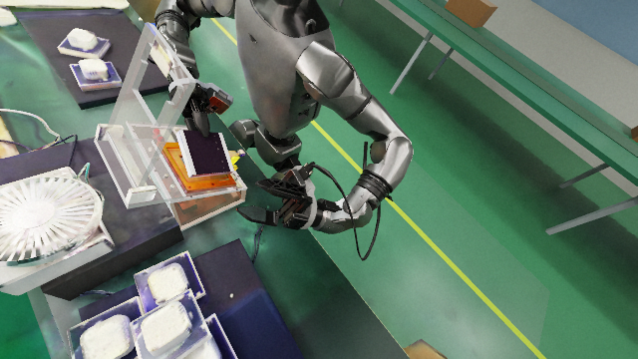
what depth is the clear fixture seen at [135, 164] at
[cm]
33.9

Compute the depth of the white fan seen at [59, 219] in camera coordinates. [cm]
32.4

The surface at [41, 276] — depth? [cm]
32.3

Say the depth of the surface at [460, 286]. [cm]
151.2

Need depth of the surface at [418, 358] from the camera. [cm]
102.2

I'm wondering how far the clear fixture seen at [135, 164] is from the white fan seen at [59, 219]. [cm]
12.1

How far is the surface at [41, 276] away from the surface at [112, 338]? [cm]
12.7

